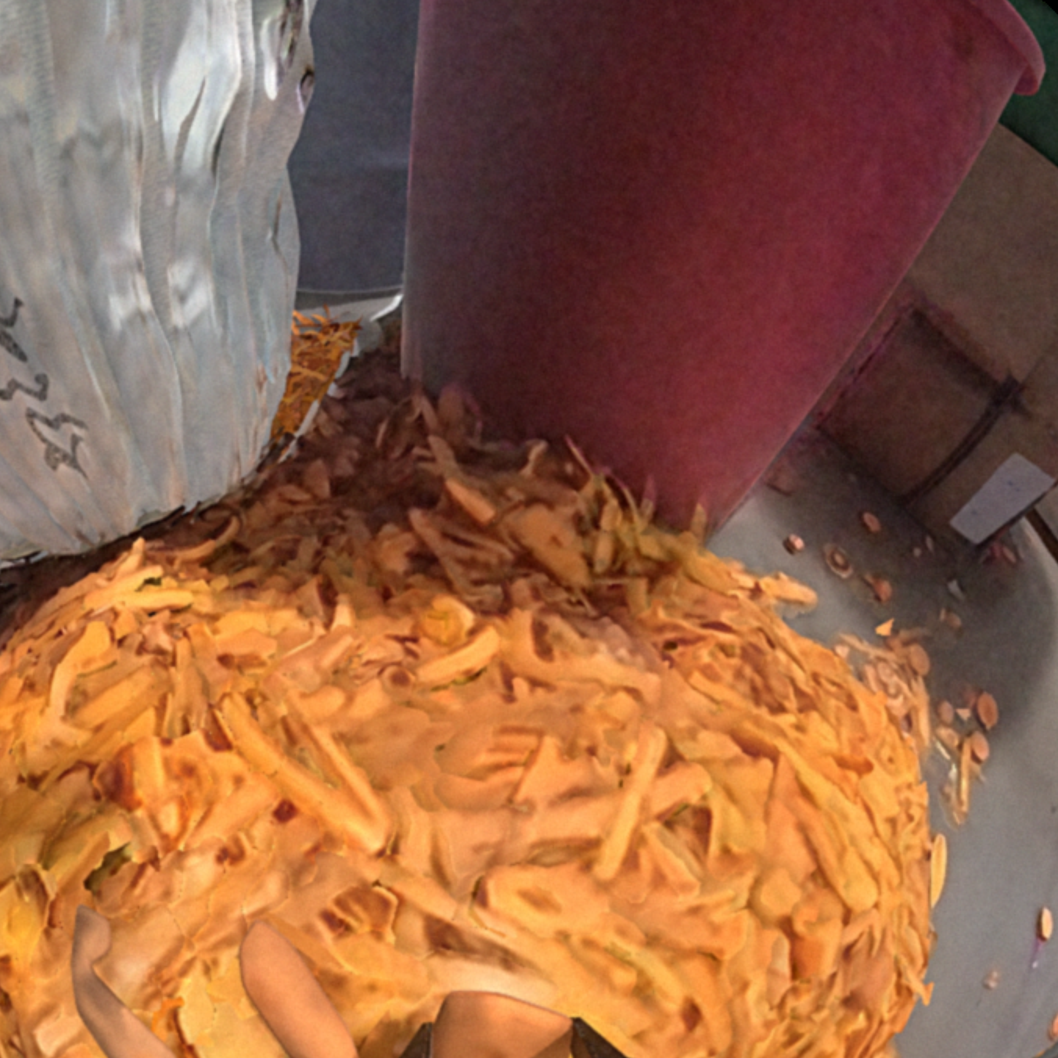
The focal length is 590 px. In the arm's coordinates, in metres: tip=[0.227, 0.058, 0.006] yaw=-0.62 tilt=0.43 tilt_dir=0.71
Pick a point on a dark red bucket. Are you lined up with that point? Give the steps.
Dark red bucket: pixel (786, 121)
Going straight down, the gripper lands at: (479, 1005)
Error right in the picture: about 0.131 m
Error up in the picture: about 0.318 m
Picture right, in the arm's axes = (cos(yaw), sin(yaw)) = (cos(-0.62), sin(-0.62)) = (0.814, -0.581)
Picture up, in the arm's axes = (-sin(yaw), cos(yaw)) = (0.581, 0.814)
Move = error right * picture right + error up * picture up = 0.131 * (0.814, -0.581) + 0.318 * (0.581, 0.814) = (0.291, 0.183) m
Target = tip + move = (0.227, 0.058) + (0.291, 0.183) = (0.518, 0.241) m
Length of the move = sqrt(0.291^2 + 0.183^2) = 0.344 m
Lined up (within 0.02 m)? 0.344 >= 0.02, so no
